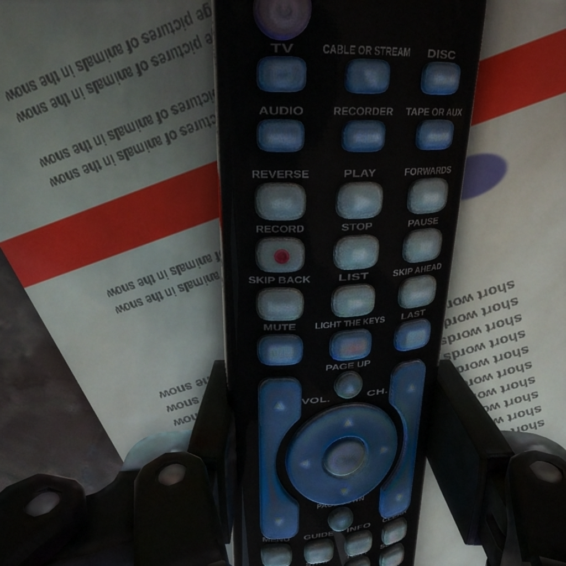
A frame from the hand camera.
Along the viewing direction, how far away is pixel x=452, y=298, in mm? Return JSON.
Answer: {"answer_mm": 126}
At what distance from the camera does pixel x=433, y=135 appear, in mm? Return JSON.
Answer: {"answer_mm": 84}
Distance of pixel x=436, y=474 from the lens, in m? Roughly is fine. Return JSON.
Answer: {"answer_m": 0.11}
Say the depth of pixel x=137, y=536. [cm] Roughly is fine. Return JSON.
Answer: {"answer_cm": 6}
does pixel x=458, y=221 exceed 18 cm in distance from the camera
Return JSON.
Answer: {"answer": false}
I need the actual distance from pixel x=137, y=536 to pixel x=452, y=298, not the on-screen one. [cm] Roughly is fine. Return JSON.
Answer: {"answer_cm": 9}
